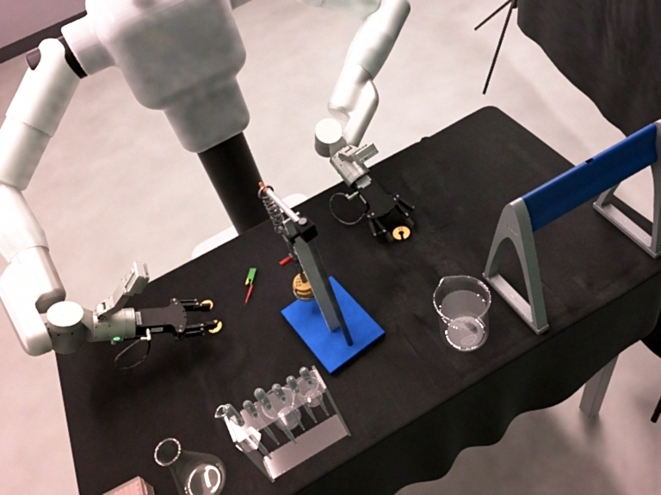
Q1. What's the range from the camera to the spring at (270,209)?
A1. 909 millimeters.

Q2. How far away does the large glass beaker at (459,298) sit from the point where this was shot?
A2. 983 millimeters.

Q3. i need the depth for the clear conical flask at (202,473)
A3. 899 millimeters.

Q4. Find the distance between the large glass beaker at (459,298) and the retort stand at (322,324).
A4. 270 millimeters.

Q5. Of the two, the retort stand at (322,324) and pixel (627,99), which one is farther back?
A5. Pixel (627,99).

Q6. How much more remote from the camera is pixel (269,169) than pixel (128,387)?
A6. 1488 millimeters.

